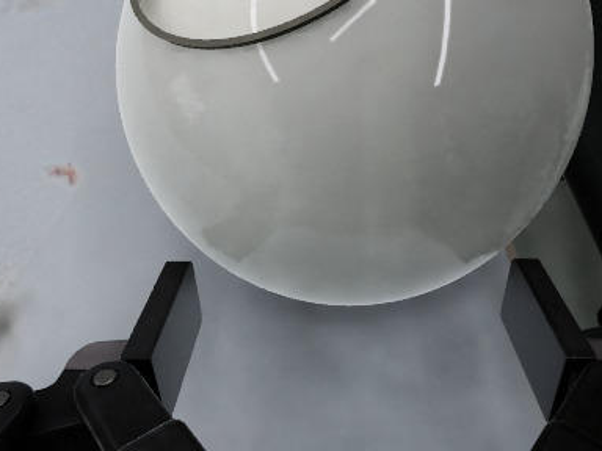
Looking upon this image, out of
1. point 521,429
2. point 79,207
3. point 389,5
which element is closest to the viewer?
point 389,5

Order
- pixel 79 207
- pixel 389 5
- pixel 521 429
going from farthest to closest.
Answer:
pixel 79 207 → pixel 521 429 → pixel 389 5

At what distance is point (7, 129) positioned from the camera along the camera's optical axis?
7.94 inches

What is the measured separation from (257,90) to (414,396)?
4.00 inches

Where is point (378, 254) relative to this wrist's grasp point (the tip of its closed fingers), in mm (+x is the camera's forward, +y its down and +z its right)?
(-42, -5, 3)

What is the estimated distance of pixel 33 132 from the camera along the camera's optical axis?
20.1 centimetres

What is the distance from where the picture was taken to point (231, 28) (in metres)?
0.113

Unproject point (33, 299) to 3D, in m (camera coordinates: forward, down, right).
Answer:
(0.172, 0.024, -0.085)

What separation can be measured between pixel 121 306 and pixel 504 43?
0.134 meters

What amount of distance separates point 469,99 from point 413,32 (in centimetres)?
1.7

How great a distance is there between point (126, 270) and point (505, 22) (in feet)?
0.439

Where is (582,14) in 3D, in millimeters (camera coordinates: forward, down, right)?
(115, -47, 63)

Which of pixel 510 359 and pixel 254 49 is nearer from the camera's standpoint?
pixel 254 49

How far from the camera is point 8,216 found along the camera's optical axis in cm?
18.6

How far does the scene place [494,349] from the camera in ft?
0.522

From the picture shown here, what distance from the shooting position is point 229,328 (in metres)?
0.166

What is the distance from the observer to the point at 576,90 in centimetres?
11.6

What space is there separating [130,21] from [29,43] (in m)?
0.119

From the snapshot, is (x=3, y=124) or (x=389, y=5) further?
(x=3, y=124)

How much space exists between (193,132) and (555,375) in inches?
3.72

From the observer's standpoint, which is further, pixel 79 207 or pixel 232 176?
pixel 79 207

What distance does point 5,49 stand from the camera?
0.219 metres

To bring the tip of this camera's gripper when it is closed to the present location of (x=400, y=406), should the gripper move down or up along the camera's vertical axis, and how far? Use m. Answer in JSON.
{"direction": "down", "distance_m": 0.041}

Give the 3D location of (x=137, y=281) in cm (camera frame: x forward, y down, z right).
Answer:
(17.4, 1.8, -5.3)

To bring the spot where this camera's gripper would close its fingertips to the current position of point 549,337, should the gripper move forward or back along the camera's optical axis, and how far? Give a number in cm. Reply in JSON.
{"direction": "back", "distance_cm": 4.3}

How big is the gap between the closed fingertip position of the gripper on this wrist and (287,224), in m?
0.049

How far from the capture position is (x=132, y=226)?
182 mm
